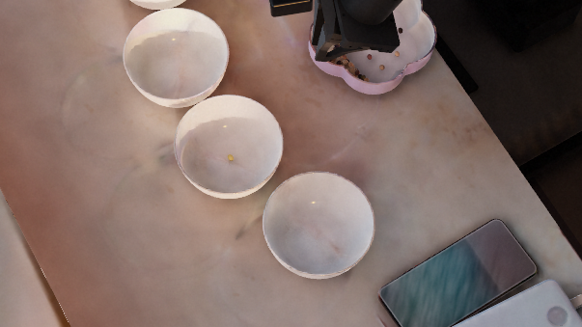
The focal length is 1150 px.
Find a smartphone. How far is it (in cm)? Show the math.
Position in the image: (463, 269)
Edge pixels: (393, 322), (519, 243)
Apparent size = √((519 - 393)² + (322 - 243)²) = 149 px
Actual size ≈ 16.6 cm
Distance = focal length × actual size / apparent size = 1150 × 16.6 / 149 = 128.1 cm
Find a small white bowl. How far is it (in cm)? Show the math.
Position in the image: (213, 126)
Edge pixels: (191, 183), (266, 108)
Apparent size = √((266 - 191)² + (183 - 108)²) = 106 px
Actual size ≈ 12.1 cm
Distance = focal length × actual size / apparent size = 1150 × 12.1 / 106 = 131.3 cm
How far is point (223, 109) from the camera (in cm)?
128.4
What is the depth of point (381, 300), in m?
1.225
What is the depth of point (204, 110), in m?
1.275
